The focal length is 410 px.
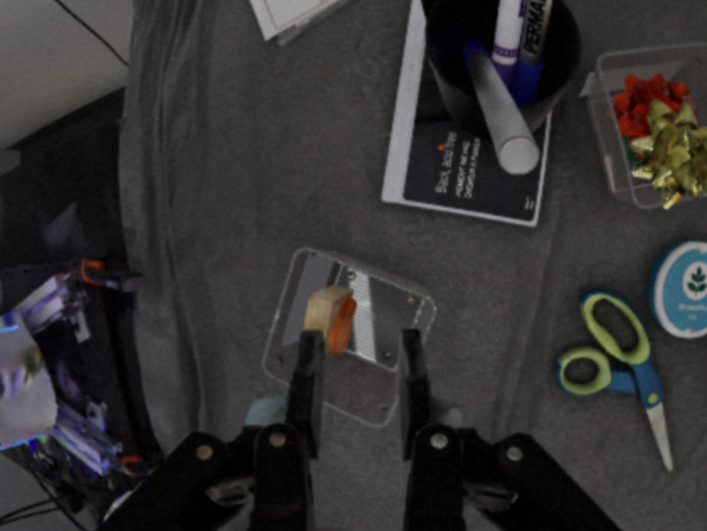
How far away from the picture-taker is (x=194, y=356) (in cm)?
39.8

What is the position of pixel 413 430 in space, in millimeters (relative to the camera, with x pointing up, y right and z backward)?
(-44, 16, -102)

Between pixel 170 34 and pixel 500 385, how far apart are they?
48.1cm

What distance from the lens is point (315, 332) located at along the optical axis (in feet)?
0.43

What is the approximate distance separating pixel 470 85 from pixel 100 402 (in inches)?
21.93

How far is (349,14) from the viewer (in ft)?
1.03

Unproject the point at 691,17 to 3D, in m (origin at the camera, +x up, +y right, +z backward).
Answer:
(0.217, 0.297, -0.223)

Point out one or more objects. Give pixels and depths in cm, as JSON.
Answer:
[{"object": "tan block", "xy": [334, 314], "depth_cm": 29.8}, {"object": "silver marker", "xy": [509, 128], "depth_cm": 12.6}, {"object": "gold gift bow", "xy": [691, 145], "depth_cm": 16.9}]

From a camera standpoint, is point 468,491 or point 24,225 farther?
point 24,225

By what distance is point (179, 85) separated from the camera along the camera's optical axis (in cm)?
36.7

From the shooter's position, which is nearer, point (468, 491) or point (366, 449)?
point (468, 491)

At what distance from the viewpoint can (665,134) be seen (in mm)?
193

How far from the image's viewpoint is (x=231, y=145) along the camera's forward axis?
14.24 inches

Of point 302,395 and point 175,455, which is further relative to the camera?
point 302,395

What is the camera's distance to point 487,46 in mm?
239

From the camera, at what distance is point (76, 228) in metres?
0.44

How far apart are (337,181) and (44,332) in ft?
1.63

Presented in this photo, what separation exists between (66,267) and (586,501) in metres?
0.56
